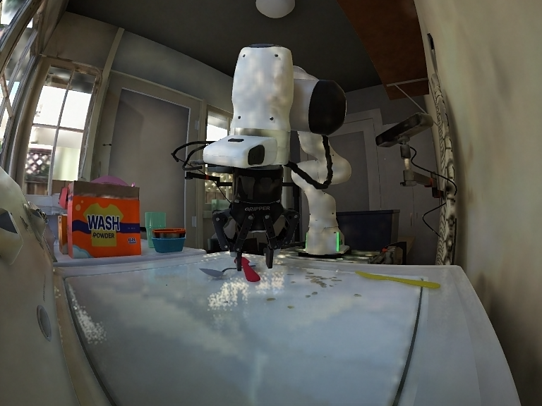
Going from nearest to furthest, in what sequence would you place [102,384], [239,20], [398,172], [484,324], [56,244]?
[102,384] → [484,324] → [56,244] → [239,20] → [398,172]

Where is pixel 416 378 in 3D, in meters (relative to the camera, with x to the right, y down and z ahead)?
(0.099, 0.120, 0.107)

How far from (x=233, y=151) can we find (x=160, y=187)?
4.913ft

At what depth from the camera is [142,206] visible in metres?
1.44

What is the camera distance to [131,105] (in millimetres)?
1353

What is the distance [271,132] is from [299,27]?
5.528 ft

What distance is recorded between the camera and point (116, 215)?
59.1cm

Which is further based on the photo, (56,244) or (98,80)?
(98,80)

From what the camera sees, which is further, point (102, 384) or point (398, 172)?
point (398, 172)

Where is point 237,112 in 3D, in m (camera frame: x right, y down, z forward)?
(-0.045, -0.122, 0.299)

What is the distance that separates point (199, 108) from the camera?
6.001 feet

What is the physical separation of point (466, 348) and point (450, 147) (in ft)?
2.18

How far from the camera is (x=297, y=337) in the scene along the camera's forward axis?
186mm

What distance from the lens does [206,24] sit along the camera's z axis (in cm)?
133.5

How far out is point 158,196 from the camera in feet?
5.04

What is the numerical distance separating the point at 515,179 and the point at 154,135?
1.82 meters

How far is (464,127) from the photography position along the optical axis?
45.5cm
